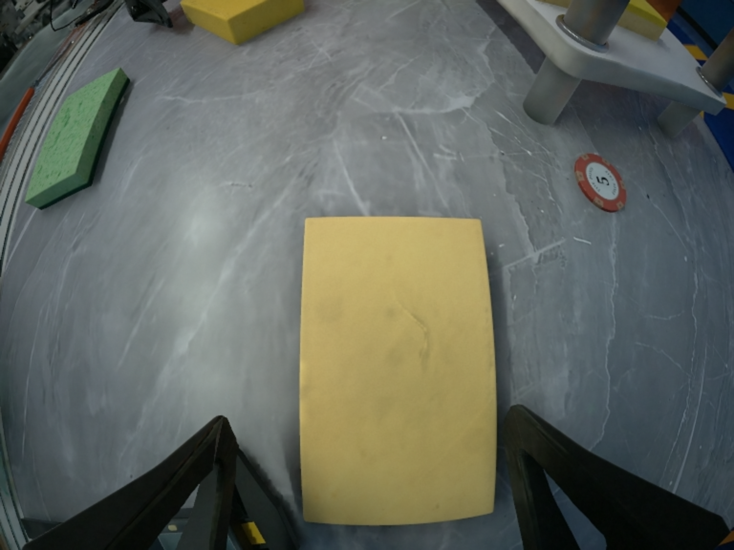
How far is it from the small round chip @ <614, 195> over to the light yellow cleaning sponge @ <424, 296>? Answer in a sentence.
I get 0.141 meters.
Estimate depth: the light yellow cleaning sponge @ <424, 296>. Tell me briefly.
Around 0.110 meters.
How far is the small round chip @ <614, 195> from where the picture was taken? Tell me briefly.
Around 0.145 meters.
